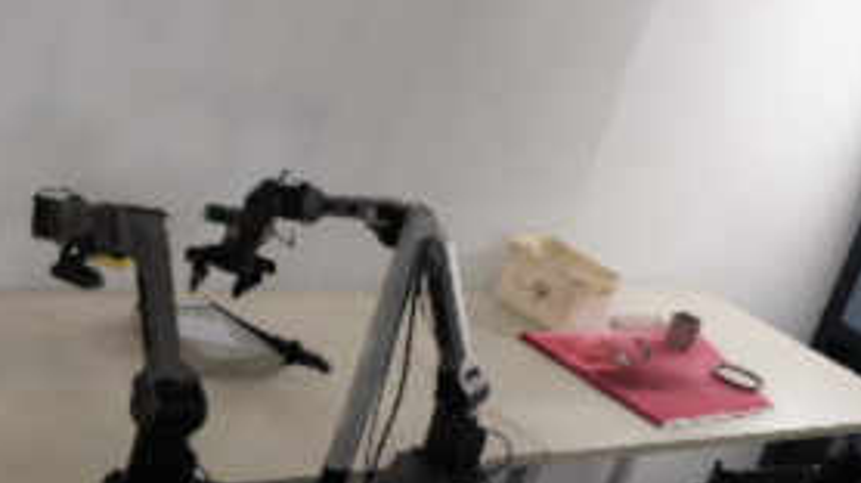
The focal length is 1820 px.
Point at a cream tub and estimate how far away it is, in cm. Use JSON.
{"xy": [580, 286], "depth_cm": 383.1}
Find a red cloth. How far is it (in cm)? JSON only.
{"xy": [686, 394], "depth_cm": 373.7}
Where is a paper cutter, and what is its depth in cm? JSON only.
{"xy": [218, 354], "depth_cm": 311.7}
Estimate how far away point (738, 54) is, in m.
4.198
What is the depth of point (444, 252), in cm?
288.7
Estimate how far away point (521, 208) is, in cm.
397.7
